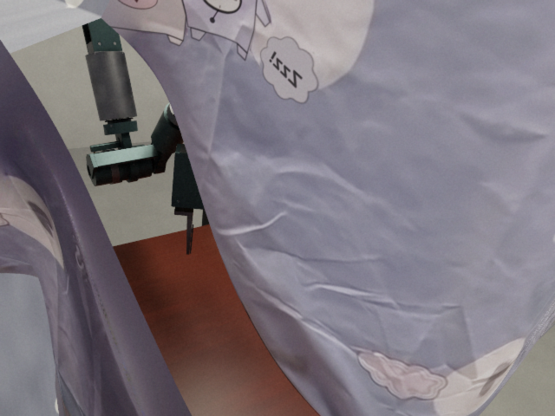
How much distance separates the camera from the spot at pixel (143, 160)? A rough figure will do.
30 in.
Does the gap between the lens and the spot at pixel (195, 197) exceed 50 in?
No.
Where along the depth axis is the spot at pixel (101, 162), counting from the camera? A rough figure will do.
28 in.
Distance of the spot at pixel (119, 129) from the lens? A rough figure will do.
29 in.
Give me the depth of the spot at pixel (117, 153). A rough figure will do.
29 in.
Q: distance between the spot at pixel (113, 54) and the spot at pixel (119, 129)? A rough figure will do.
5 in.
